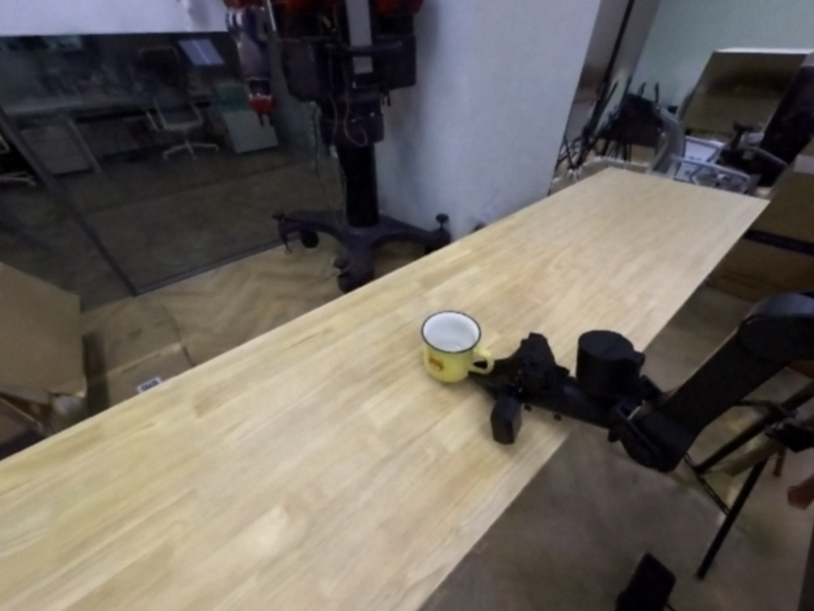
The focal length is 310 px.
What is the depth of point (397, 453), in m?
0.450
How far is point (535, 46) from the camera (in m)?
1.594
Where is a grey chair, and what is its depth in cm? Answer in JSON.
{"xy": [675, 152], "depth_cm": 158.5}
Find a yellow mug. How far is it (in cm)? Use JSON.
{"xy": [455, 359], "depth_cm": 48.7}
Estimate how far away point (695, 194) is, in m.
1.086
